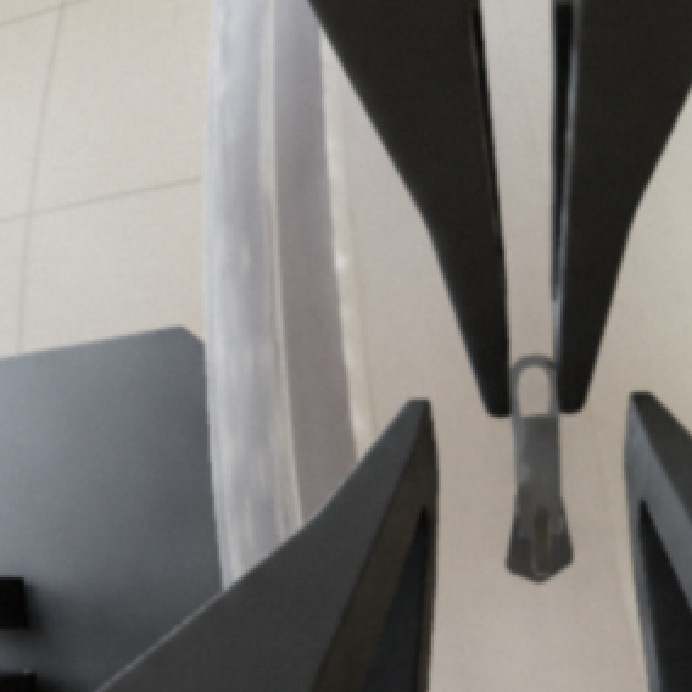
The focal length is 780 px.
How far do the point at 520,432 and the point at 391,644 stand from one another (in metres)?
0.037

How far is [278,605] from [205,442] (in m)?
0.673

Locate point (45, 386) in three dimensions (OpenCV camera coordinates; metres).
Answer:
(-0.314, 0.048, 0.775)

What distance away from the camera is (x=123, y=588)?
0.701 meters

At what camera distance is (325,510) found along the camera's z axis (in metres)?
0.078

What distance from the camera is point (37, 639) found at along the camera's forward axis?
0.706 metres

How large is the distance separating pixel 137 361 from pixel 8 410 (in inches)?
6.43

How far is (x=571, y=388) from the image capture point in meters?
0.104

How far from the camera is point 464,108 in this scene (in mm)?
80

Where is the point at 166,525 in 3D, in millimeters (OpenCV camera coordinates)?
(-170, 168, 707)

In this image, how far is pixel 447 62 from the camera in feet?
0.251

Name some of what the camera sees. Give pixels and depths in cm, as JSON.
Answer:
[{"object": "dark grey zipper slider", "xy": [537, 434], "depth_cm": 11.2}]

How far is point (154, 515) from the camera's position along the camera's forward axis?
0.713 meters

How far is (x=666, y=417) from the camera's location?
0.293 ft
